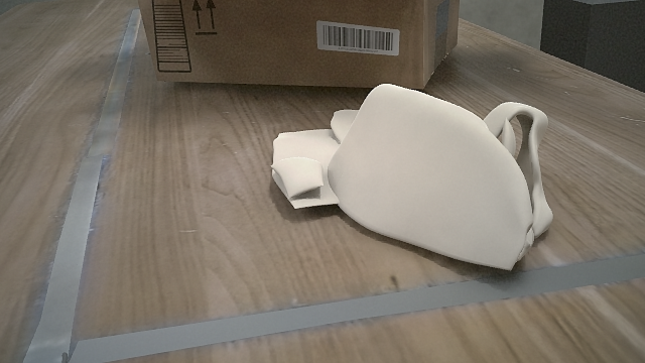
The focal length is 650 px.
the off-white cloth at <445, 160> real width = 8.6 centimetres
